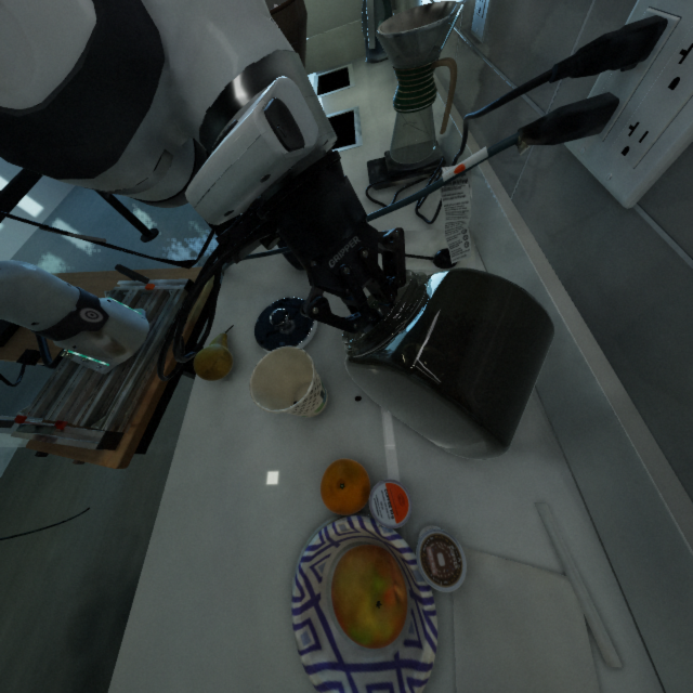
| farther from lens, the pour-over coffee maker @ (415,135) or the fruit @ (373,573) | The pour-over coffee maker |
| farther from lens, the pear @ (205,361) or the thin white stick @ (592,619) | The pear |
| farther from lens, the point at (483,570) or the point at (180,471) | The point at (180,471) |
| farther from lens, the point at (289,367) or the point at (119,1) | The point at (289,367) |
